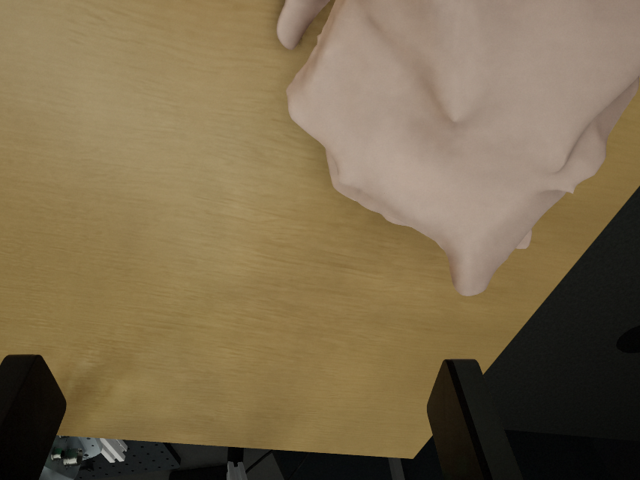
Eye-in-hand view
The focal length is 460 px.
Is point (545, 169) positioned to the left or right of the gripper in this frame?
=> Right.
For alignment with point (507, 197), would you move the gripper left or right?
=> Right.
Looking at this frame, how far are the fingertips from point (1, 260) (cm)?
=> 29.2 centimetres.
